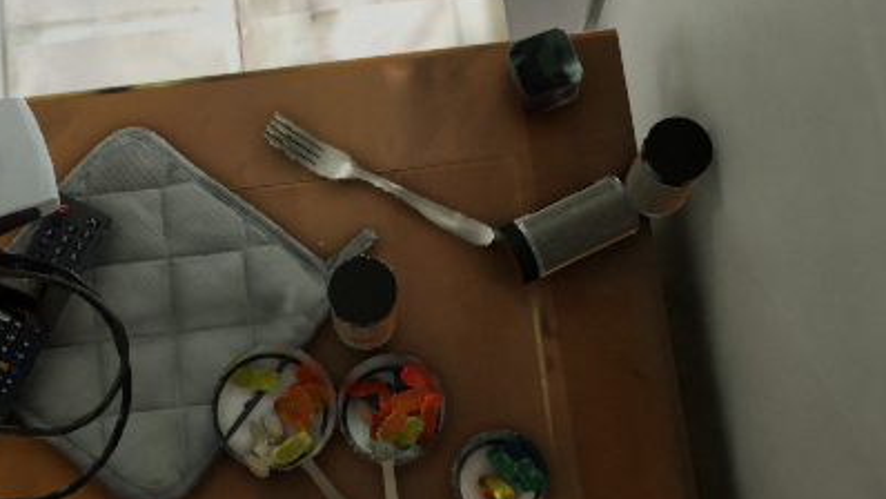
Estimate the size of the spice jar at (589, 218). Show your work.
Actual span: about 7.7 cm
Endpoints: (530, 247), (632, 199)
Apparent span = sqrt((632 - 530)^2 + (247 - 199)^2) = 113 px
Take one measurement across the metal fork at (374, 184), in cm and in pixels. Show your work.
Actual span: about 17.5 cm
Endpoints: (267, 127), (485, 244)
Apparent span = sqrt((485 - 267)^2 + (244 - 127)^2) = 247 px
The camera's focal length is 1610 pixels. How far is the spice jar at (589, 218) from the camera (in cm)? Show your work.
Distance from the camera = focal length * actual span / apparent span = 1610 * 7.7 / 113 = 109.7 cm
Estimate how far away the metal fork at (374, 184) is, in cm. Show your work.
Distance from the camera = focal length * actual span / apparent span = 1610 * 17.5 / 247 = 114.1 cm
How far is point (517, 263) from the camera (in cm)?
108.1
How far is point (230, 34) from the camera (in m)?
2.117
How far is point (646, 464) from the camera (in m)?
1.081
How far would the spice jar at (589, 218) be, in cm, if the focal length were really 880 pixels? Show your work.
Distance from the camera = focal length * actual span / apparent span = 880 * 7.7 / 113 = 60.0 cm
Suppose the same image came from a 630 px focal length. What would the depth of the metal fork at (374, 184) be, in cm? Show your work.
Distance from the camera = focal length * actual span / apparent span = 630 * 17.5 / 247 = 44.6 cm
